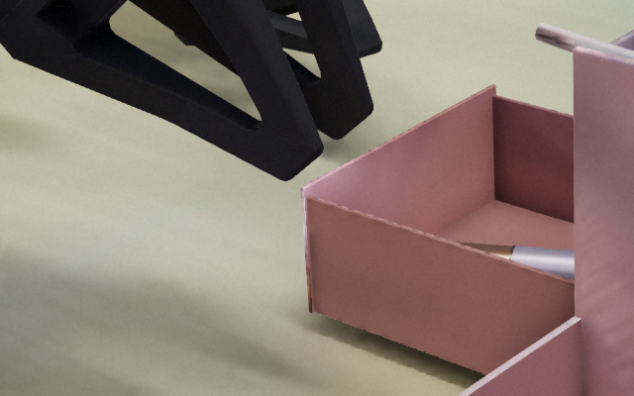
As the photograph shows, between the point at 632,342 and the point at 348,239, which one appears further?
the point at 348,239

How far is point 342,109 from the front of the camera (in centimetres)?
52.6

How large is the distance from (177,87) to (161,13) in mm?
44

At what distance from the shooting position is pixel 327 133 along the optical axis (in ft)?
1.74

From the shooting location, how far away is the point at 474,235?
2.115ft

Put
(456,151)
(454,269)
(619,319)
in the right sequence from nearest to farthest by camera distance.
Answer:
(619,319), (454,269), (456,151)

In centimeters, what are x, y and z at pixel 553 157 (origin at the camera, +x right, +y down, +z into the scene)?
(7.3, -1.2, 64.4)

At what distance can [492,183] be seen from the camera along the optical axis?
664mm

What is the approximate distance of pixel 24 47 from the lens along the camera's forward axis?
50.4 cm

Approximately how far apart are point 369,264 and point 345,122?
0.229ft

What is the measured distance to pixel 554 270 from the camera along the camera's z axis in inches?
23.55

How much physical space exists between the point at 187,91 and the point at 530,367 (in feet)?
0.36

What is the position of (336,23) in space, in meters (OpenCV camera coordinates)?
(0.005, -0.044, 0.517)

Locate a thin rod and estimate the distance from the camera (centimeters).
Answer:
[544,36], 50.8 centimeters

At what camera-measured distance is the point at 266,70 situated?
0.49 metres

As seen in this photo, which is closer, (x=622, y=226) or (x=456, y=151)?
(x=622, y=226)

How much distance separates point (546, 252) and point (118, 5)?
0.535ft

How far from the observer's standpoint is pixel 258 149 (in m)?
0.51
